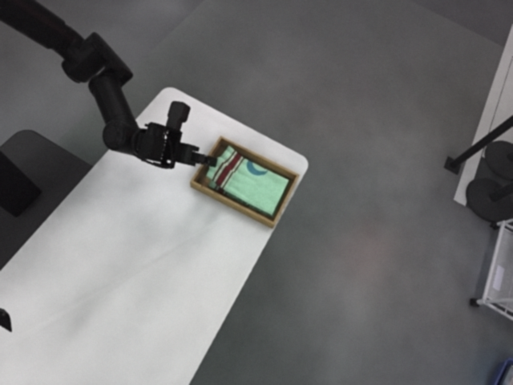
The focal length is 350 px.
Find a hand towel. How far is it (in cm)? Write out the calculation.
Pixel: (244, 184)
Edges: (236, 200), (255, 163)
Size in pixels = √((255 − 236)² + (200 − 163)²) = 42 px
True size ≈ 14.4 cm
Distance from the camera = focal length × true size / size in pixels = 350 × 14.4 / 42 = 120.0 cm
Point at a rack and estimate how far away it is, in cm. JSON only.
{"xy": [502, 293], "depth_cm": 189.9}
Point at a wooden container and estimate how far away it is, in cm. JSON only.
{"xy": [220, 145], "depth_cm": 121.2}
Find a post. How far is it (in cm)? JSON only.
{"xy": [495, 204], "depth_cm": 218.2}
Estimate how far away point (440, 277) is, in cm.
198.0
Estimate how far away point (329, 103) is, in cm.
238.7
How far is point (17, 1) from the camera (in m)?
0.777
